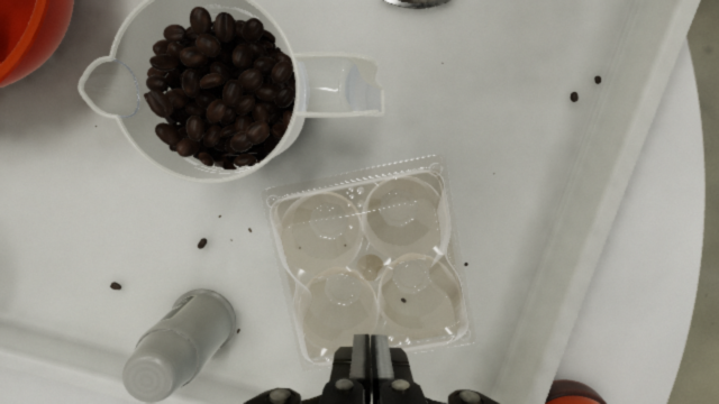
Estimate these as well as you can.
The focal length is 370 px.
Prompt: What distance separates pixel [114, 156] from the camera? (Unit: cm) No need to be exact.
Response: 25 cm

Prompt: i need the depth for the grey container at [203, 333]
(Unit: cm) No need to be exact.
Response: 22 cm

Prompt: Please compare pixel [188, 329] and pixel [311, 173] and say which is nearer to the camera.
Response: Pixel [188, 329]

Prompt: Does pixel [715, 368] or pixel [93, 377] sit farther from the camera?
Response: Pixel [715, 368]

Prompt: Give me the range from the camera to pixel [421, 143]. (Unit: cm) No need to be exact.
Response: 25 cm

